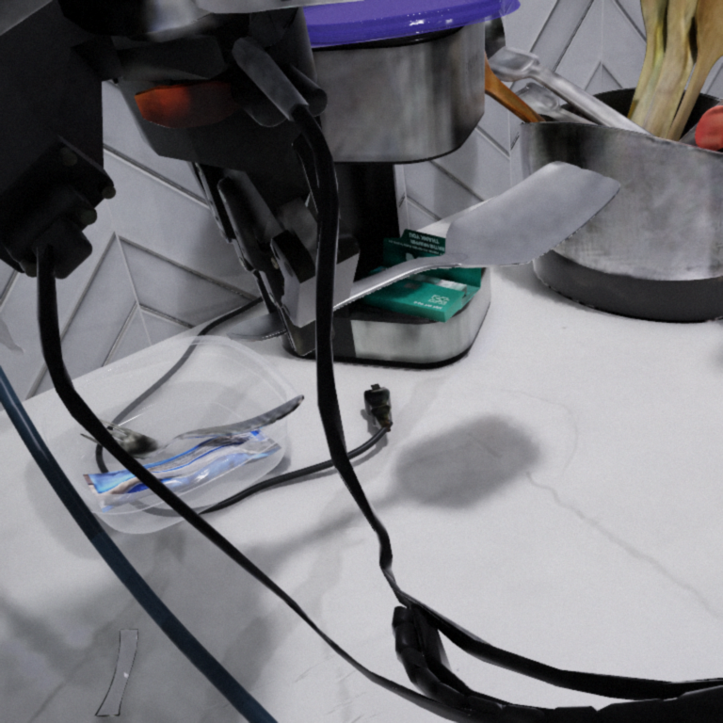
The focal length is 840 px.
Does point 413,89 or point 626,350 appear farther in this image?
point 626,350

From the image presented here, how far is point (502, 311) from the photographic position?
72.6 centimetres

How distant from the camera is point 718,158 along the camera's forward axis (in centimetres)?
58.6

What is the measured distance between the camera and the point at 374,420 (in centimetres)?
59.5

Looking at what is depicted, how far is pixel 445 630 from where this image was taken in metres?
0.209

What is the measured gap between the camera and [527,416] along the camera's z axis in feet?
1.959

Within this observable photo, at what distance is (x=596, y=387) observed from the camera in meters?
0.616

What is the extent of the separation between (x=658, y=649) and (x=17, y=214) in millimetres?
364

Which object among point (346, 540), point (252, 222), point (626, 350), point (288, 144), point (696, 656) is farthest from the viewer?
point (626, 350)

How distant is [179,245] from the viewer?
0.730m

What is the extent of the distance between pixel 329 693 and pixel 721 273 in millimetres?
432

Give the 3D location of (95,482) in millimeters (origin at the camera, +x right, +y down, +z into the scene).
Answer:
(-175, 80, 552)

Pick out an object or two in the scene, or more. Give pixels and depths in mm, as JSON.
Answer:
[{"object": "silver spatula", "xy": [547, 197], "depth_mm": 473}, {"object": "dark blue cable", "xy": [182, 636], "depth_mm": 386}, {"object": "black power cord", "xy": [383, 406], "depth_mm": 598}, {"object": "steel fork", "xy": [144, 443], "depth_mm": 617}]

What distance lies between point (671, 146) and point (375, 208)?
0.843 feet

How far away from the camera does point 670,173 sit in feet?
1.972

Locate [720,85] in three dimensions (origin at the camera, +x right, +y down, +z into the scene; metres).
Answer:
(0.477, -0.367, 1.114)

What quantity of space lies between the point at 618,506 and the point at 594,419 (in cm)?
8.8

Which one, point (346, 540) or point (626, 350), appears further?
point (626, 350)
